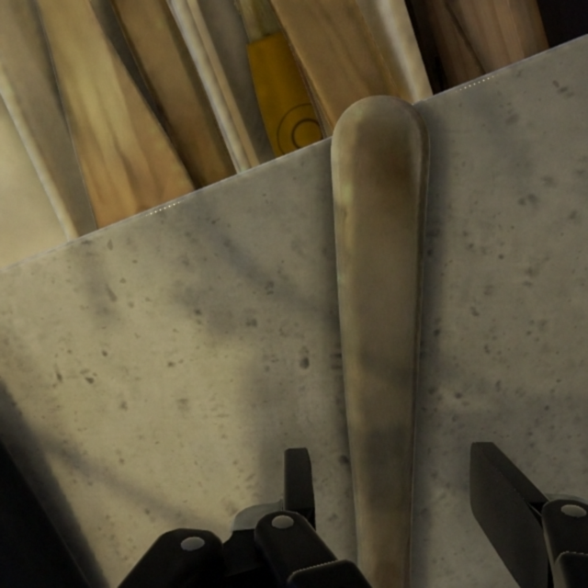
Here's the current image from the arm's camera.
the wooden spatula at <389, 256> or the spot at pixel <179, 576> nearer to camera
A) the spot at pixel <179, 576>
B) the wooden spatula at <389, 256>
A
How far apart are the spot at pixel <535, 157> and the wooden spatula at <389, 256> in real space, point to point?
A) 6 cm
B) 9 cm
A
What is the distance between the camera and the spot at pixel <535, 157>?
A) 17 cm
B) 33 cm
A
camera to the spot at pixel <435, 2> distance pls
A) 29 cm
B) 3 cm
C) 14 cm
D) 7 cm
A
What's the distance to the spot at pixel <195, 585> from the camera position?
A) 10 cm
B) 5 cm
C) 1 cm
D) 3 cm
A
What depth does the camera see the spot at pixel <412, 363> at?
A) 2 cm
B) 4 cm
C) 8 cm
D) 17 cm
D
